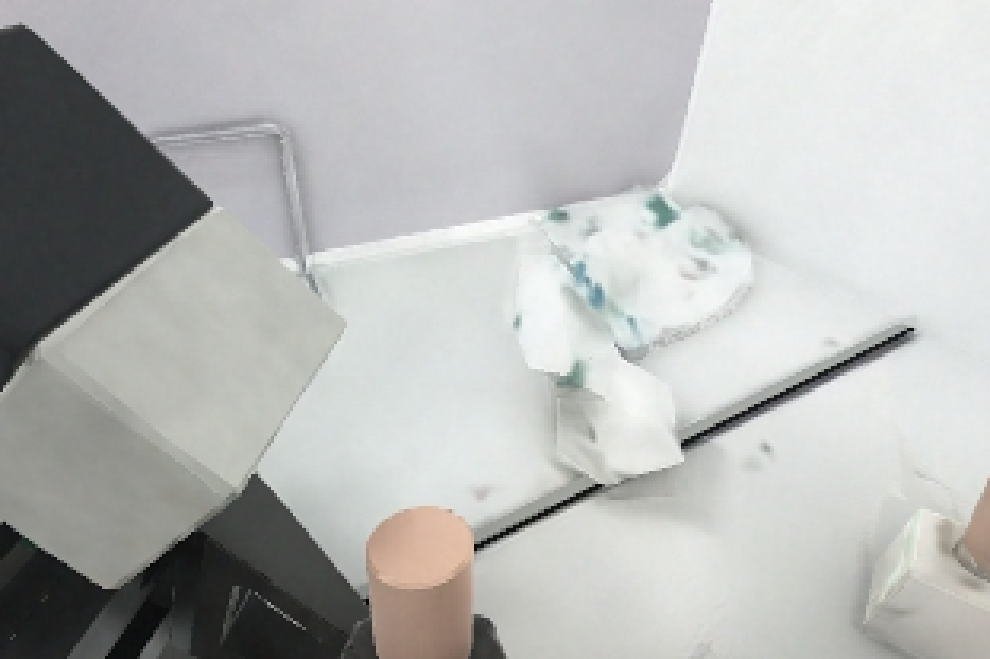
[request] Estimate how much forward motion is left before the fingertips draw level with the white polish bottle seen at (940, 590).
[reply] 38 mm
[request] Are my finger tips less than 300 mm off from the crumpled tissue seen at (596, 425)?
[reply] yep
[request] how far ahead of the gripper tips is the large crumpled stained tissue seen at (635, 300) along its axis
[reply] 196 mm
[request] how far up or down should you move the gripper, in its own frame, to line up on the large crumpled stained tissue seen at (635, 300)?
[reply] down by 21 mm
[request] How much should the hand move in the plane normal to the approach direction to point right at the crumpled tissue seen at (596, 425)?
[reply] right by 62 mm and down by 32 mm
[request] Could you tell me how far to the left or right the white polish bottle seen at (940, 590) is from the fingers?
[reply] right by 128 mm
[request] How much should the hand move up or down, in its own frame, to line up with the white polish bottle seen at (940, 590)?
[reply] down by 33 mm
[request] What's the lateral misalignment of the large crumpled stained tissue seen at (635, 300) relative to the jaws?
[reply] right by 101 mm
